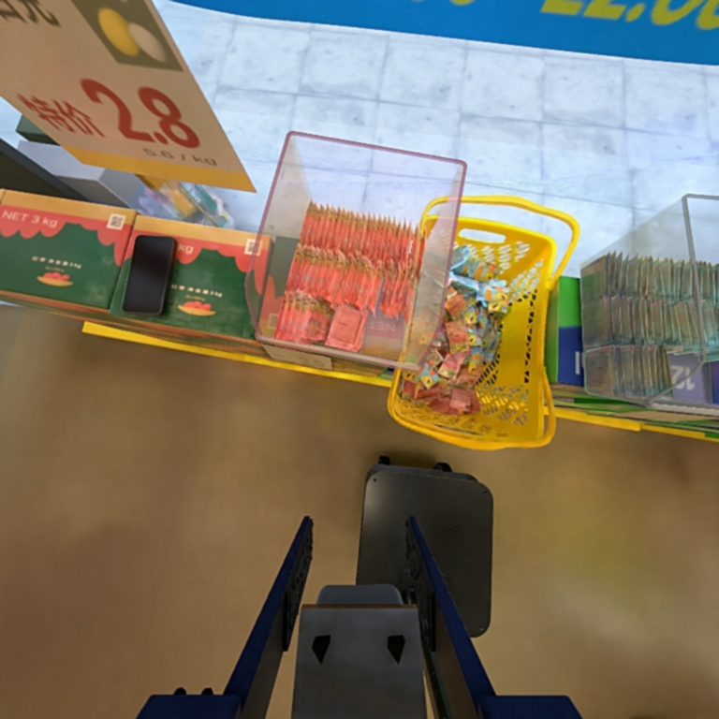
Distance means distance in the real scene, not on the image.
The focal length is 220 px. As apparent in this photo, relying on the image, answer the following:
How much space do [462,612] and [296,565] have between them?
47.28 inches

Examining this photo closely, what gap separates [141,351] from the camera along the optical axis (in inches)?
52.75

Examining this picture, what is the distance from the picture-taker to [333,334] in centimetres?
39.2

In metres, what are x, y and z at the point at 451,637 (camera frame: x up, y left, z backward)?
(-0.101, -0.034, -0.081)

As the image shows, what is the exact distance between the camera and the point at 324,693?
45 millimetres

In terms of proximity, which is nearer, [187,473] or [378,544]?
[378,544]

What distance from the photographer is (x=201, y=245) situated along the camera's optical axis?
446mm

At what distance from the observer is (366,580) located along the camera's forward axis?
0.85 m

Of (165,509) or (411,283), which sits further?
(165,509)

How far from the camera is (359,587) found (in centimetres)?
6.4

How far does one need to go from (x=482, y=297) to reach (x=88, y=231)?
88.6 centimetres

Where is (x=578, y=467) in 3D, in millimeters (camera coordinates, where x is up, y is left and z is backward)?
(-611, -1235, -1249)

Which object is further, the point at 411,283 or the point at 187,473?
the point at 187,473

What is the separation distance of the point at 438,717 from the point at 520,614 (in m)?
1.06

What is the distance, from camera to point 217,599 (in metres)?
1.16

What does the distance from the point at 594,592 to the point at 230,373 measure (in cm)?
231.5

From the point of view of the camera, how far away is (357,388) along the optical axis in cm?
130.9
